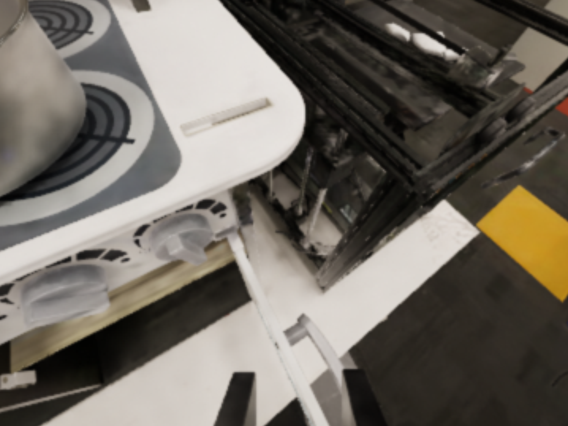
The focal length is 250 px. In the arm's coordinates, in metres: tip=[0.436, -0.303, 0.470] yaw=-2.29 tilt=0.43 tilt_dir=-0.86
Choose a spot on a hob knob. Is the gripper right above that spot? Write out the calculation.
Hob knob: pixel (76, 293)
Going straight down, the gripper lands at: (274, 351)
Gap right in the image ≈ -0.126 m
Gap up in the image ≈ 0.042 m
Image right, in the arm's axes = (cos(yaw), sin(yaw)) = (cos(-2.29), sin(-2.29)) = (-0.659, -0.752)
Image up, in the arm's axes = (-sin(yaw), cos(yaw)) = (0.752, -0.659)
Move = gap right × image right + gap up × image up = -0.126 × (-0.659, -0.752) + 0.042 × (0.752, -0.659) = (0.115, 0.067) m
New position = tip + move = (0.436, -0.303) + (0.115, 0.067) = (0.551, -0.236) m
Distance to move = √(0.115² + 0.067²) = 0.133 m
Lined up (within 0.02 m)? 0.133 ≥ 0.02, so no
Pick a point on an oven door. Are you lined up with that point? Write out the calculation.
Oven door: pixel (265, 312)
Going straight down, the gripper lands at: (274, 351)
Gap right in the image ≈ -0.015 m
Gap up in the image ≈ 0.038 m
Image right, in the arm's axes = (cos(yaw), sin(yaw)) = (cos(-2.29), sin(-2.29)) = (-0.659, -0.752)
Image up, in the arm's axes = (-sin(yaw), cos(yaw)) = (0.752, -0.659)
Move = gap right × image right + gap up × image up = -0.015 × (-0.659, -0.752) + 0.038 × (0.752, -0.659) = (0.038, -0.014) m
New position = tip + move = (0.436, -0.303) + (0.038, -0.014) = (0.474, -0.317) m
Distance to move = √(0.038² + (-0.014)²) = 0.040 m
Lined up (within 0.02 m)? 0.040 ≥ 0.02, so no
